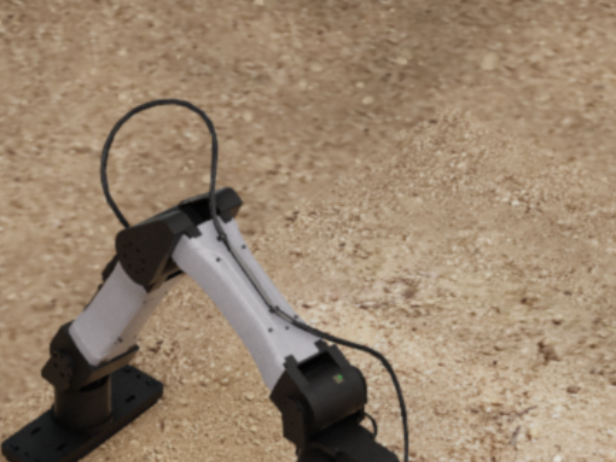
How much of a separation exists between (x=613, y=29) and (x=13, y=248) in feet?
2.808

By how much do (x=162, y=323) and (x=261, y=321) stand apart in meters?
0.587

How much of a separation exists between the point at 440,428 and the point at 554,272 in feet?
1.047

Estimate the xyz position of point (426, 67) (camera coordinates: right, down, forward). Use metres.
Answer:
(0.145, -0.201, 5.359)

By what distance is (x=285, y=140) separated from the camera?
17.178 ft

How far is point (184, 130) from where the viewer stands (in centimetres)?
525.5

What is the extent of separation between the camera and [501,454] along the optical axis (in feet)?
15.645

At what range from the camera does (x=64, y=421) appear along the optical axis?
187.39 inches

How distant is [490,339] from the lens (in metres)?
4.903

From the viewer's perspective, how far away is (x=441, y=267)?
502.7cm

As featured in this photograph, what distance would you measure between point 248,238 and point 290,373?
0.742 metres

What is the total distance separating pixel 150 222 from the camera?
173.89 inches

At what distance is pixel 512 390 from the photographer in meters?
4.841

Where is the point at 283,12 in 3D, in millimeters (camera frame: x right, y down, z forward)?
(-30, -275, 5463)

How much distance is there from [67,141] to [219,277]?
2.916ft

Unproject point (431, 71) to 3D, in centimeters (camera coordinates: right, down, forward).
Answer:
(15.2, -19.6, 535.2)

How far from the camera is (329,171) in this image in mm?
5184
